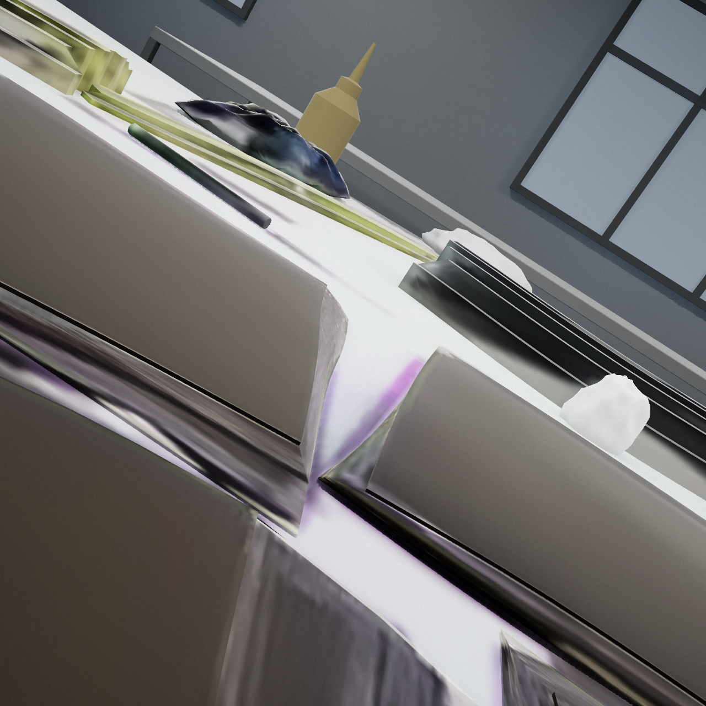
Prompt: How far is the surface at (65, 611) from me, looking through this camera?
A: 17.7 cm
B: 3.2 cm
C: 5.7 cm
D: 10.0 cm
Response: D

Prompt: How much distance separates the camera from the surface at (216, 565)?
A: 12.7 cm
B: 8.3 cm
Response: A

Prompt: Estimate the distance from the camera to the surface at (81, 253).
A: 22.0 cm
B: 34.1 cm
Response: A

Prompt: What is the Euclidean distance between the surface at (65, 611) and the surface at (389, 667)?
A: 11.4 cm
B: 3.2 cm
C: 6.1 cm
Response: C

Prompt: Can you tell how far the surface at (389, 667) is from the camera?
A: 13.5 cm
B: 27.3 cm
Response: A

Prompt: From where this photo was taken, how far away is the surface at (200, 217)?
A: 35.0 cm
B: 69.2 cm
Response: A

Prompt: Is the surface at (118, 559) in excess of 8.2 cm from the lens?
A: No
B: Yes
Response: B

